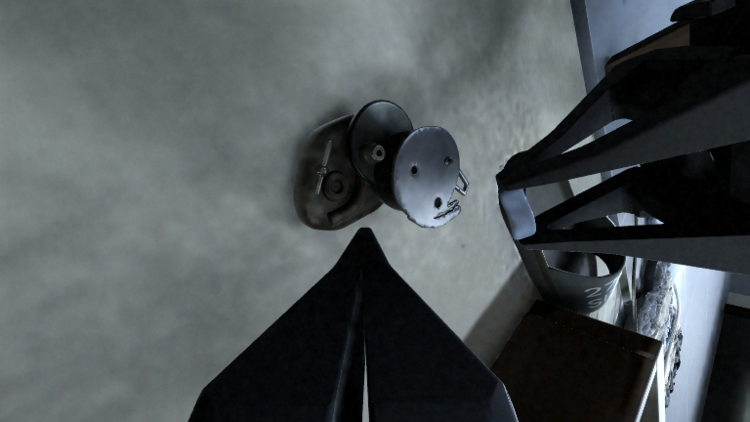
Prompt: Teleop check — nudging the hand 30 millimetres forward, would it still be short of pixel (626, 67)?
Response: yes

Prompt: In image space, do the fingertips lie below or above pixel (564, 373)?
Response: above

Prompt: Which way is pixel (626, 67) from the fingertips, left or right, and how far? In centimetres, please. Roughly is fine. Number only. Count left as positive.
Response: -11

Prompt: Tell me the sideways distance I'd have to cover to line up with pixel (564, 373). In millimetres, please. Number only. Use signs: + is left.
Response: -179

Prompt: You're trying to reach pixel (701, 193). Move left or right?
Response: right

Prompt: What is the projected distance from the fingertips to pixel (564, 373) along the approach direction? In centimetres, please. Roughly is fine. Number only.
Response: 4

